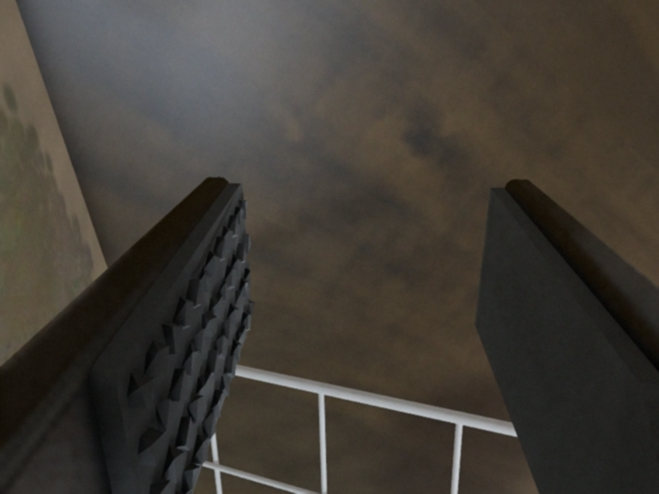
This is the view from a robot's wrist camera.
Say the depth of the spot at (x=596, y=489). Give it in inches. 1.8 inches
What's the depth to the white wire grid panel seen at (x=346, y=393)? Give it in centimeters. 19.4 centimeters
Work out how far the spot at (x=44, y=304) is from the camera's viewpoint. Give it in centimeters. 15.6 centimeters
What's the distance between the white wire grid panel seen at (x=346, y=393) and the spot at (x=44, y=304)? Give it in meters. 0.101 meters
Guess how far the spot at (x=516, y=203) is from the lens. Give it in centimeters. 7.7 centimeters
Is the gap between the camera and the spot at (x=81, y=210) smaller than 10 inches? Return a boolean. true
